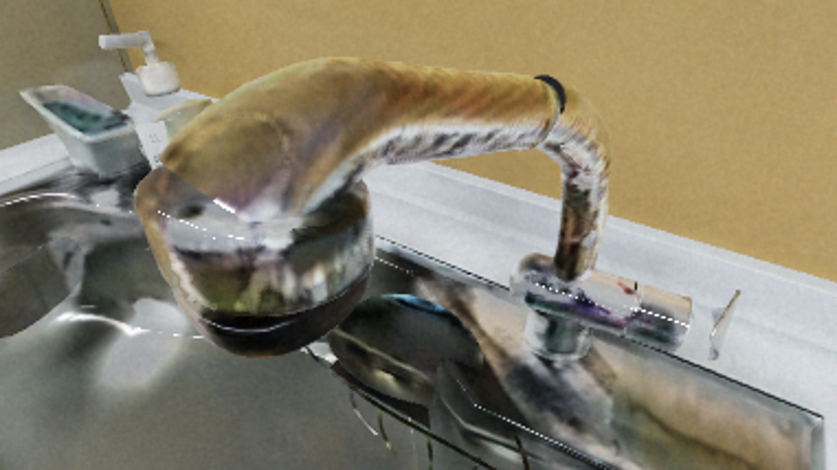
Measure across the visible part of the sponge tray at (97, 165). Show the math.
Actual size ≈ 8.0 cm
Opposite edges: (68, 152), (93, 98)
Apparent size = √((93 - 68)² + (152 - 98)²) = 60 px
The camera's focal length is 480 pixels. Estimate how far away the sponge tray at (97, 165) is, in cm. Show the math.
Depth = focal length × actual size / apparent size = 480 × 8.0 / 60 = 64.0 cm
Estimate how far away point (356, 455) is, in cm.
53.8
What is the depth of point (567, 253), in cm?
33.7
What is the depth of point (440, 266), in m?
0.475
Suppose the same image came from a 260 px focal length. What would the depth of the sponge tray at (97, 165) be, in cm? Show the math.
Depth = focal length × actual size / apparent size = 260 × 8.0 / 60 = 34.7 cm
